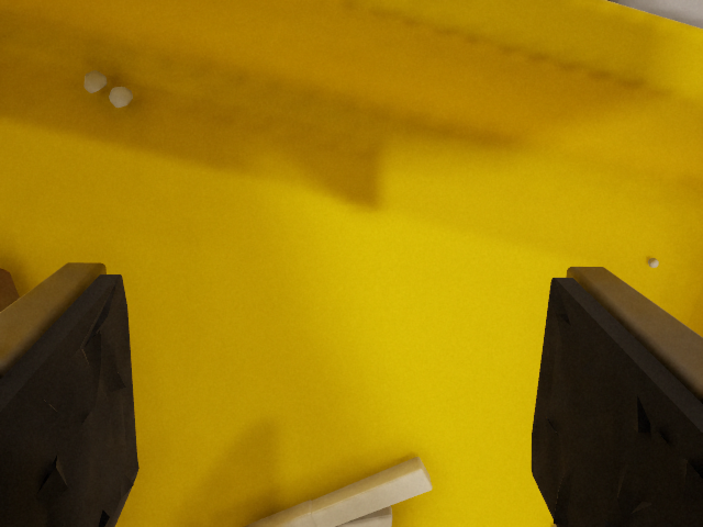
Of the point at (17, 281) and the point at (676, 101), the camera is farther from the point at (17, 281).
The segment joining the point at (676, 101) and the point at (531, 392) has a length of 0.073 m.
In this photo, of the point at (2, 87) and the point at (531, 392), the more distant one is the point at (531, 392).
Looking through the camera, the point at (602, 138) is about 0.123 m away.
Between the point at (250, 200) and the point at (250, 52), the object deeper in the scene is the point at (250, 200).
